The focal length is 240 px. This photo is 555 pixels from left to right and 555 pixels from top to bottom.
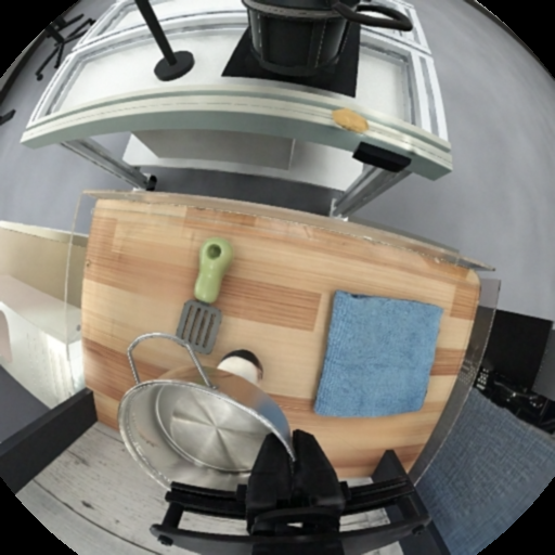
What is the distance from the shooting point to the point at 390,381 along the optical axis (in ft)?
0.567

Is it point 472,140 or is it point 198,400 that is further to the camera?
point 472,140

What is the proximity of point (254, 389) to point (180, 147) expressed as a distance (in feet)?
1.699

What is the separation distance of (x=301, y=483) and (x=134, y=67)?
0.484m

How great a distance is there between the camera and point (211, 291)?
15.9 centimetres

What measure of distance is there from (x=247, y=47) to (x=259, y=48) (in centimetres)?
6.5

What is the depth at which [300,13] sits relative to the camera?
0.087 m

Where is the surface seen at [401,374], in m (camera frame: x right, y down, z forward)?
(0.108, 0.084, 0.173)

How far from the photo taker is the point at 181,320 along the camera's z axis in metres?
0.168

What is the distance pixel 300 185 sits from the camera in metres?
0.675

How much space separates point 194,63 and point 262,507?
41.6cm

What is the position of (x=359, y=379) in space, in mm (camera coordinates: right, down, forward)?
(67, 84, 172)

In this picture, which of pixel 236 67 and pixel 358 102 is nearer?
pixel 236 67

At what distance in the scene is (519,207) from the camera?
0.683 m

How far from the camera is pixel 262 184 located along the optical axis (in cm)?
67.4

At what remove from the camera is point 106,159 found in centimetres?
41.0

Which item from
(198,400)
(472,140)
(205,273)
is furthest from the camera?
(472,140)
